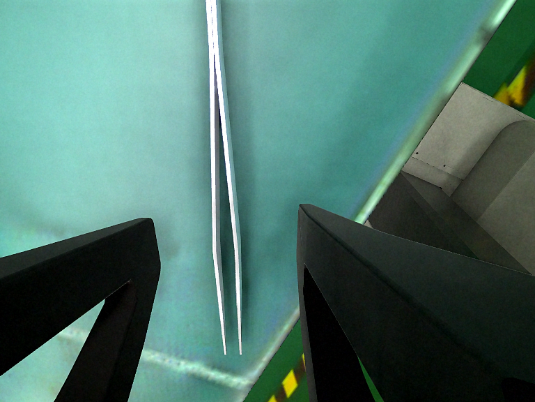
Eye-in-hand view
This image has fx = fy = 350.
Please report the distance between the fingertips and the surface at (159, 153). (Unit: cm)
3.0 centimetres

Advance the TCP 3 centimetres along its approach direction: would it remain short of the surface at (331, 122)?
Nope

How far do the arm's fingertips sit from the surface at (105, 107) in cm?
4.4 centimetres

